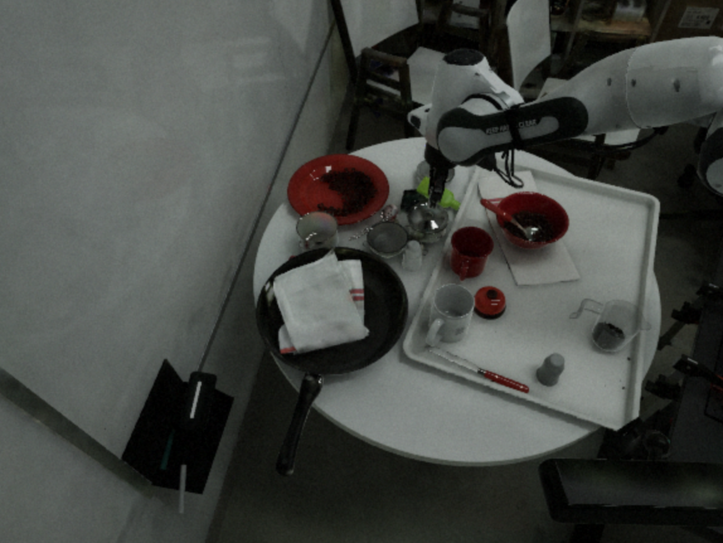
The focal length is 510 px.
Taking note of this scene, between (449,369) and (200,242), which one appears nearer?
(449,369)

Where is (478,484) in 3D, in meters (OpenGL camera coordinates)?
(0.360, -0.657, -1.558)

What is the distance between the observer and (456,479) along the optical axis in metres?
1.569

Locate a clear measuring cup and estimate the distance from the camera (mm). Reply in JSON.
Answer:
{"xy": [609, 313], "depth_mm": 1015}

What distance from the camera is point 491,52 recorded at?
242.7 centimetres

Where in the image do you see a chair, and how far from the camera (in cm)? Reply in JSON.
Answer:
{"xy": [522, 54], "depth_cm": 198.4}

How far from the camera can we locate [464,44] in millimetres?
2727

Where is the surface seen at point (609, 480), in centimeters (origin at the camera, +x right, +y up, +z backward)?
(17.8, -15.1, -36.2)

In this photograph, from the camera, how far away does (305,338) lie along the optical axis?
1004 mm

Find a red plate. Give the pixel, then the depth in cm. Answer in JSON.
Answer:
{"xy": [306, 187], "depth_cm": 132.4}

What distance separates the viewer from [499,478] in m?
1.567

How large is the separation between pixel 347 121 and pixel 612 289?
1887mm

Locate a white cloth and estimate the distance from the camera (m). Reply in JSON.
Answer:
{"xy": [325, 319], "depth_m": 1.015}

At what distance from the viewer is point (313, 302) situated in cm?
101.4

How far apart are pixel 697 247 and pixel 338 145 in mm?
1679

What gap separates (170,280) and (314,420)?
85.8 cm

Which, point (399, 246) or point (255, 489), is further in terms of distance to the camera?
point (255, 489)

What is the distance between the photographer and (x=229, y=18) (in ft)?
3.804

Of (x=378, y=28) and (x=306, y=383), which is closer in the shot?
(x=306, y=383)

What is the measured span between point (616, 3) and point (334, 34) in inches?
50.38

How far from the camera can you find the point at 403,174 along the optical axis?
1.354 metres
